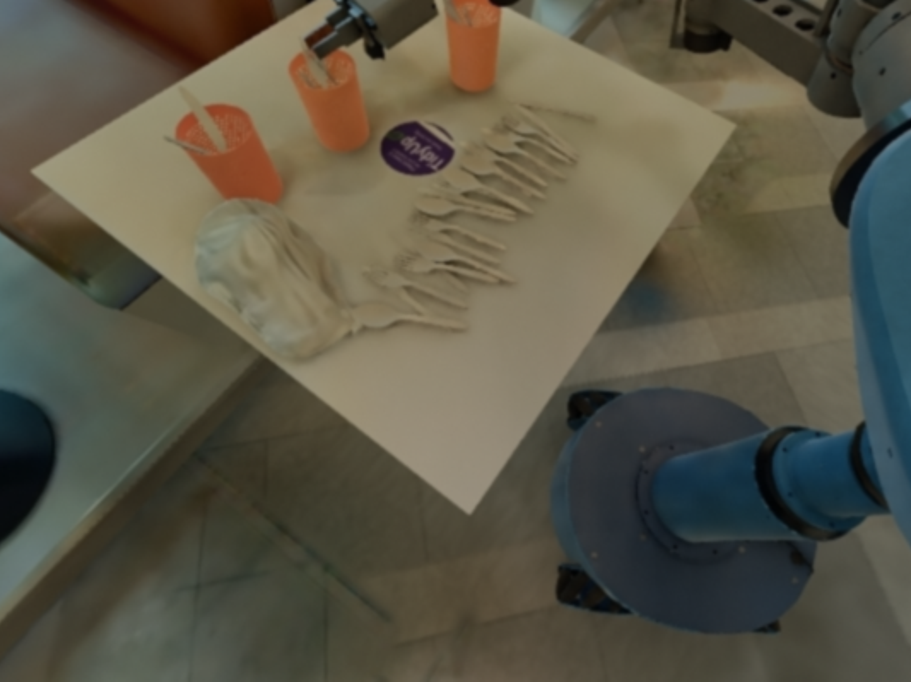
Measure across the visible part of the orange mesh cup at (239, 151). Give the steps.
Actual size ~ 8.4 cm
Opposite edges: (208, 178), (259, 135)
Size in the image = sqrt((259 - 208)**2 + (178 - 135)**2) = 67 px
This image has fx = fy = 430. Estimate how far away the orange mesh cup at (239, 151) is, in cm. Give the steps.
Distance = focal length * actual size / size in the image = 430 * 8.4 / 67 = 53.9 cm
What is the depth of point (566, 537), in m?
1.002
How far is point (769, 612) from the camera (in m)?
0.892
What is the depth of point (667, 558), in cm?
91.9
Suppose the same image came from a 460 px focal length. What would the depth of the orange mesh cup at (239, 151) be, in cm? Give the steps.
Distance = focal length * actual size / size in the image = 460 * 8.4 / 67 = 57.7 cm
